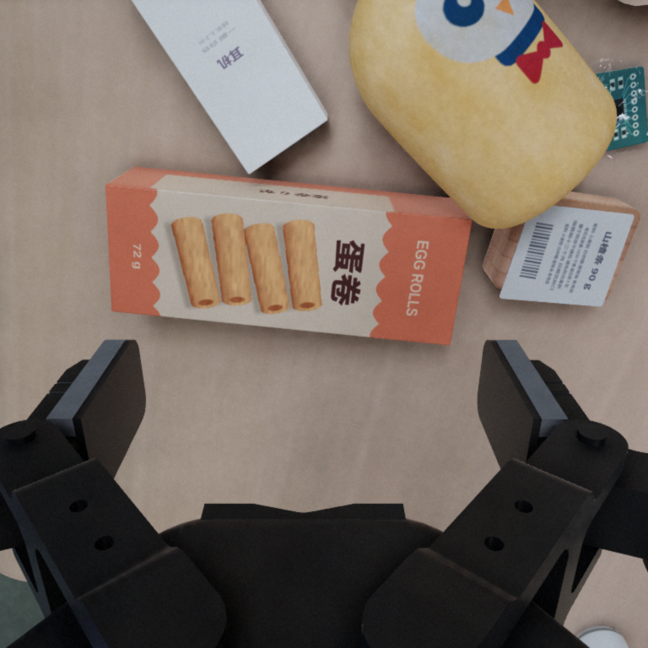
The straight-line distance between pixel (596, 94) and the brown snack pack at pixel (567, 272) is 11.8 cm.
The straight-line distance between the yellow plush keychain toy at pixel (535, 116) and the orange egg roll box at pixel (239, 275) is 19.1 cm.
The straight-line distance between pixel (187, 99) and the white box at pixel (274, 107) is 6.8 cm.
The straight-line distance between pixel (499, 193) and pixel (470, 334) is 15.8 cm.
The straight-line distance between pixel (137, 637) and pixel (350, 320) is 33.1 cm.
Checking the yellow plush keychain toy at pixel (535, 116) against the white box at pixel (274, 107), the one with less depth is the yellow plush keychain toy.
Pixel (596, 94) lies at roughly 31.5 cm from the camera.
